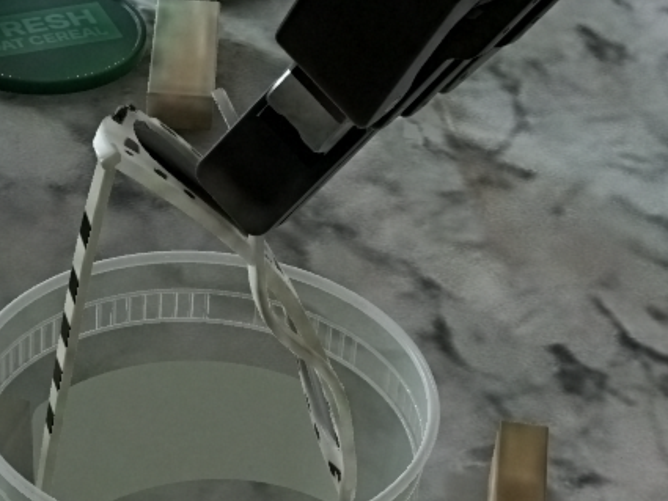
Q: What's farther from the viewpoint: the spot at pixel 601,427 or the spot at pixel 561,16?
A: the spot at pixel 561,16
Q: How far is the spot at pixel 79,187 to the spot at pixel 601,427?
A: approximately 8.5 in
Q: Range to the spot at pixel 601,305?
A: approximately 34.4 in
